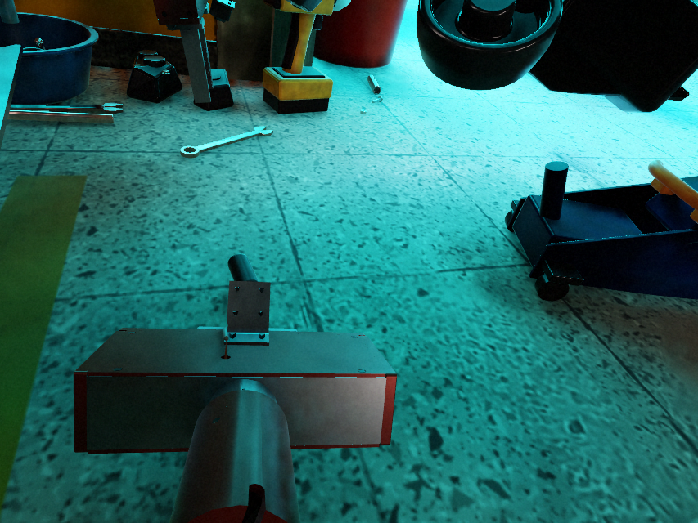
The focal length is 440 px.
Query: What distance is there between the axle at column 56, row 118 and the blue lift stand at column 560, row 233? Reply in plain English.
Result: distance from the axle at column 56, row 118 to the blue lift stand at column 560, row 233 is roughly 28.7 inches
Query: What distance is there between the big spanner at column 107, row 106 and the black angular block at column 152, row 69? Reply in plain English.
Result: distance from the big spanner at column 107, row 106 to the black angular block at column 152, row 69 is roughly 4.5 inches
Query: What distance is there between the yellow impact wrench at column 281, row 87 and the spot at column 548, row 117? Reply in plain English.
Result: distance from the yellow impact wrench at column 281, row 87 to the spot at column 548, row 117 is roughly 26.7 inches
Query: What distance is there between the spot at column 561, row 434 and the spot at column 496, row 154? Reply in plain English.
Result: distance from the spot at column 561, row 434 to the spot at column 496, row 154 is roughly 23.3 inches
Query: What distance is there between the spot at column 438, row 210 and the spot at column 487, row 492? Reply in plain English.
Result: distance from the spot at column 438, row 210 to the spot at column 487, row 492 is roughly 15.9 inches
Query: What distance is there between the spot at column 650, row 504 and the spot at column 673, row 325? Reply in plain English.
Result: distance from the spot at column 650, row 504 to the spot at column 673, row 325 is roughly 10.2 inches
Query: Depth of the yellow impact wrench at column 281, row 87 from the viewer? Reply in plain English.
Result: The distance from the camera to the yellow impact wrench at column 281, row 87 is 31.1 inches.
